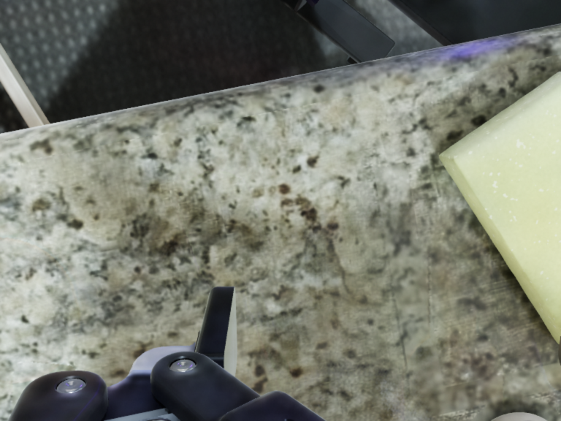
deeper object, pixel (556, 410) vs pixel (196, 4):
pixel (196, 4)
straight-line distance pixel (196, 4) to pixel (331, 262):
40.3 inches
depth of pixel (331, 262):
11.0 inches
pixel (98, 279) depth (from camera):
10.8 inches
